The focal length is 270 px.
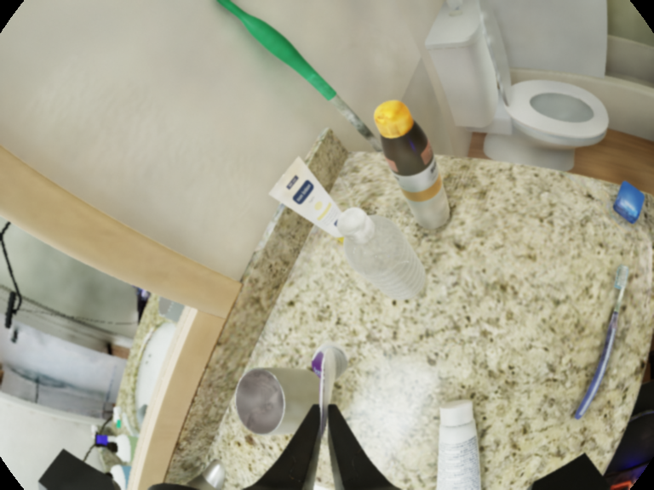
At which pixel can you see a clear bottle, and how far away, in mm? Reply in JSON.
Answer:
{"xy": [388, 247], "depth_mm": 235}

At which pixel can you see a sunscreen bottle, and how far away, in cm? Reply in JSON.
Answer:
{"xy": [424, 186], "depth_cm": 27.5}

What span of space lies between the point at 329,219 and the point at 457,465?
34.4 centimetres

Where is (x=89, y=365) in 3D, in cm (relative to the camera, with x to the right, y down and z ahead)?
(-31.3, 15.9, 23.0)

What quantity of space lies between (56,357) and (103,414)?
0.12 meters

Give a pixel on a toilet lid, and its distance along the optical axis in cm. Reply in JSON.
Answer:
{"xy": [484, 13], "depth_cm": 55.6}

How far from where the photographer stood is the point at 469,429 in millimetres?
196

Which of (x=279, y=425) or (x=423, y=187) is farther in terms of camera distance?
(x=423, y=187)

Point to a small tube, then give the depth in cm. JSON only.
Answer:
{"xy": [336, 363], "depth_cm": 18.1}

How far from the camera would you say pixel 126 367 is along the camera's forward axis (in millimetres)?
273

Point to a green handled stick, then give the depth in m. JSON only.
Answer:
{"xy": [258, 26], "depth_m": 0.278}

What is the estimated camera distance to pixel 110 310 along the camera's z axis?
0.25 metres

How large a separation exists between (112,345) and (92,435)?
0.18 meters

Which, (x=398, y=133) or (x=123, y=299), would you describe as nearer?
(x=398, y=133)

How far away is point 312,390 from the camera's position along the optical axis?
11.02 inches

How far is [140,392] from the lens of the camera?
290 millimetres

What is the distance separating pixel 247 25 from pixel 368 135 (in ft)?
0.91

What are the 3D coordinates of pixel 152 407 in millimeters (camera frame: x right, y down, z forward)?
(-275, 258, 306)

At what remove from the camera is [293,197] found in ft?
1.07

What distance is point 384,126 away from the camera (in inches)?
8.71

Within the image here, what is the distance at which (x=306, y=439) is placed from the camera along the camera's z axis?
0.290 ft
